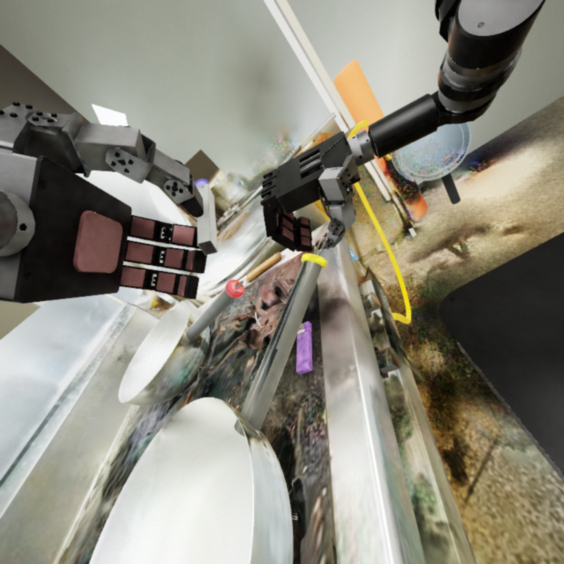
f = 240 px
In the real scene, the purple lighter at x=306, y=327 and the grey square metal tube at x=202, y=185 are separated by 24.5 cm, point to point.
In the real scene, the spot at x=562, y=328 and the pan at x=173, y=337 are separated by 86.2 cm, point to point.
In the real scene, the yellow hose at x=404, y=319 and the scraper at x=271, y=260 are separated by 40.9 cm, point to point.
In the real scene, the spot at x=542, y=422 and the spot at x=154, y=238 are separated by 68.3 cm, point to point.
